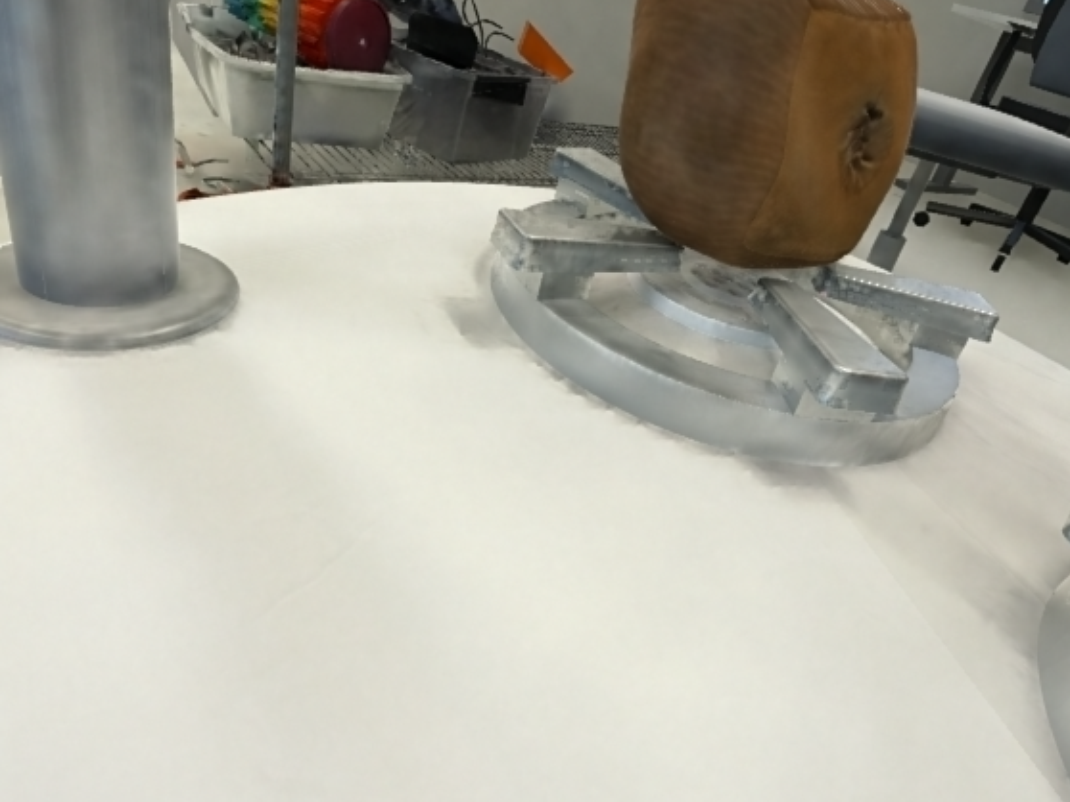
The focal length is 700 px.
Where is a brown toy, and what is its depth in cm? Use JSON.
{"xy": [769, 71], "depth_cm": 14.6}
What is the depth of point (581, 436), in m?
0.14
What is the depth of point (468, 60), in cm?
123.8
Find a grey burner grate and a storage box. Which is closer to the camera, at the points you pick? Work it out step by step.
Grey burner grate: at (863, 401), depth ~ 13.6 cm
Storage box: at (474, 114), depth ~ 122.2 cm
Depths: 13.6 < 122.2
Closer to the camera: grey burner grate
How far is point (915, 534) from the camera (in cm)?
13.8
